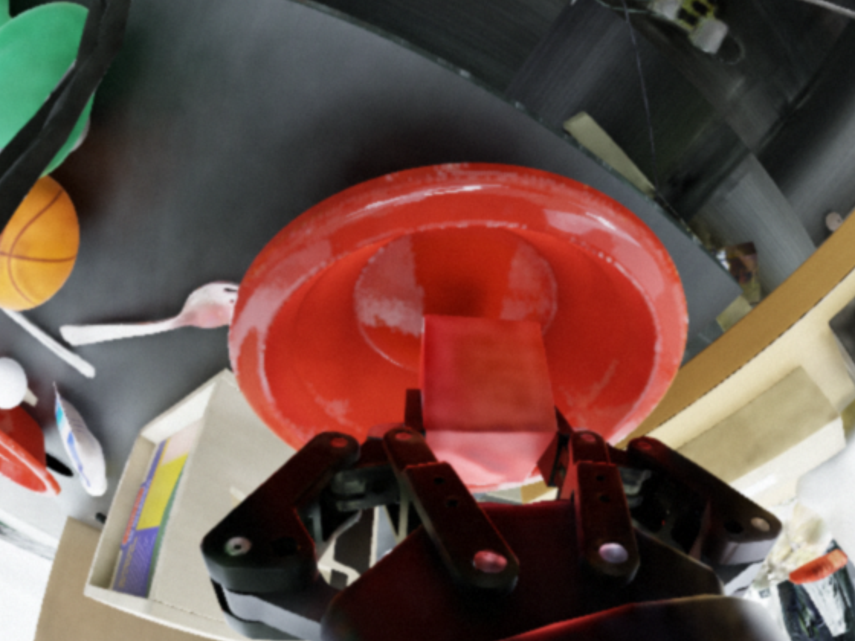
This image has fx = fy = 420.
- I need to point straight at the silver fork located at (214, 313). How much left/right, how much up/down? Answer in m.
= left by 0.123, up by 0.035
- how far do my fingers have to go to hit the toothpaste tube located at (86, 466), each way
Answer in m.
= left by 0.321, down by 0.113, forward by 0.091
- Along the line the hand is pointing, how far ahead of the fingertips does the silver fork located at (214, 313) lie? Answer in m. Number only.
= 0.032
